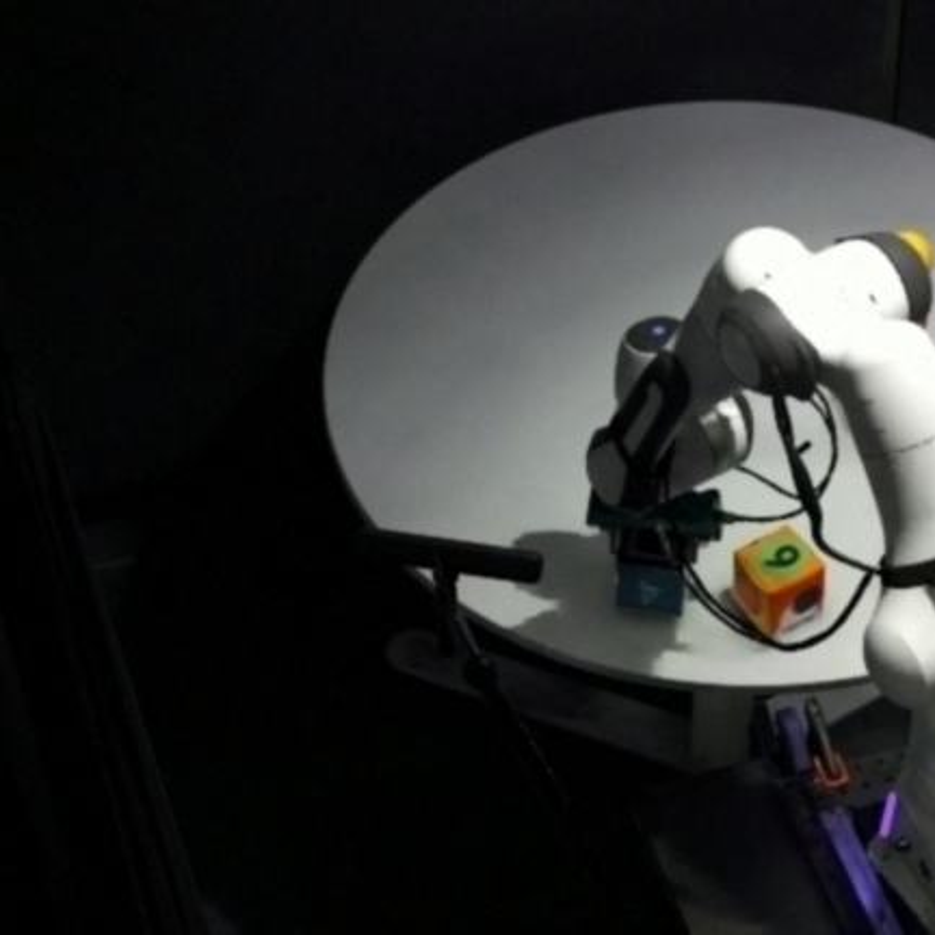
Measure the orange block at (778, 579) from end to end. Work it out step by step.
Real size ≈ 10.3 cm
Edges: (758, 539), (799, 620)
Apparent size = √((799 − 758)² + (620 − 539)²) = 91 px
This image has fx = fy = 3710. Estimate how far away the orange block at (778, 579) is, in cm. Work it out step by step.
Depth = focal length × real size ÷ apparent size = 3710 × 10.3 ÷ 91 = 419.9 cm
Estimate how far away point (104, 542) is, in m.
5.148
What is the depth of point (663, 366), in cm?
371.2
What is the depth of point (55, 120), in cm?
460.3
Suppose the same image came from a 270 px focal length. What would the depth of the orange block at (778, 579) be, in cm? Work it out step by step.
Depth = focal length × real size ÷ apparent size = 270 × 10.3 ÷ 91 = 30.6 cm
